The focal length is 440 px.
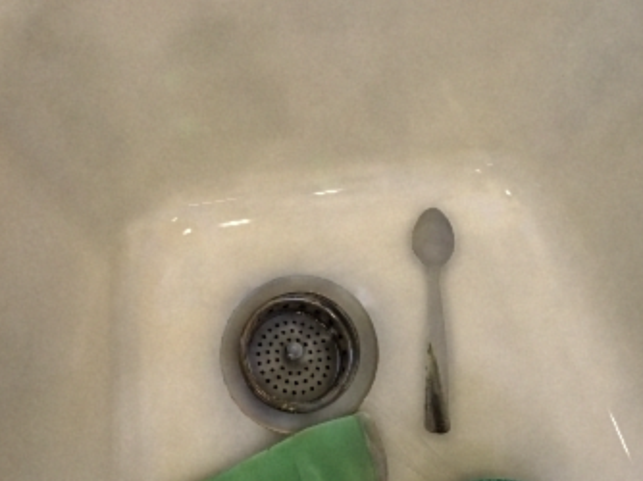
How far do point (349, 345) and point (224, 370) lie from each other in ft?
0.305

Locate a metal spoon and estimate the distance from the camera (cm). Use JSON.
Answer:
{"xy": [441, 241], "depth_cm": 35.7}

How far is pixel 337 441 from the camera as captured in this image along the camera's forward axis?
28.8cm

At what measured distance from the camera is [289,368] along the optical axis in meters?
0.327

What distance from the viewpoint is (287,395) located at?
317 millimetres

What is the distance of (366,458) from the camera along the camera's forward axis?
286 millimetres

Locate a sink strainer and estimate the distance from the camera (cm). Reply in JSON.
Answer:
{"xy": [291, 353], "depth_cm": 32.6}

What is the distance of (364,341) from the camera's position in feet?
1.069

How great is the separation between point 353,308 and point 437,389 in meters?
0.082

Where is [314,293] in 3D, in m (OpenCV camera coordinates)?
(-0.006, 0.041, 0.342)

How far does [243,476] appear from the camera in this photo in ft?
0.910

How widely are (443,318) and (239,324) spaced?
0.497 ft

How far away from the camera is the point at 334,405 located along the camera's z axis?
0.306m

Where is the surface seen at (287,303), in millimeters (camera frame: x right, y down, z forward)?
(-27, 48, 340)

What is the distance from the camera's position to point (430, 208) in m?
0.364
